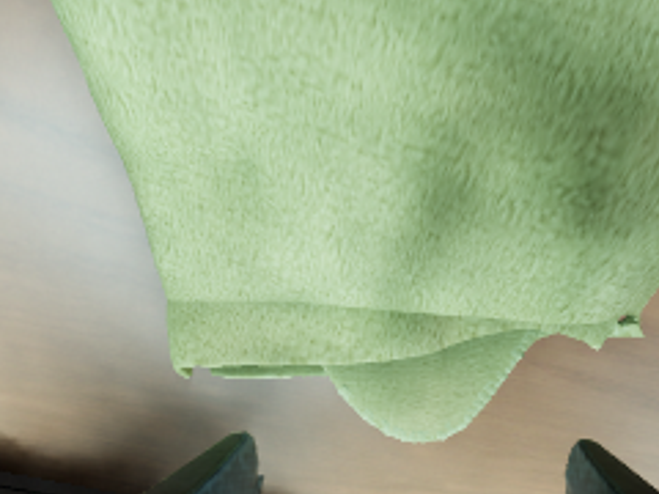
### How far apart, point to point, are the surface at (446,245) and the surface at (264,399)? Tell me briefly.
Roughly 11cm in a straight line.

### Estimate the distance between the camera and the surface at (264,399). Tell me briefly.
Approximately 19cm.

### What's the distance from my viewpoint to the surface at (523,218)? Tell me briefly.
That's 10cm.

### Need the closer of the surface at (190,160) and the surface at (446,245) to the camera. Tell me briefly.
The surface at (446,245), it seems.

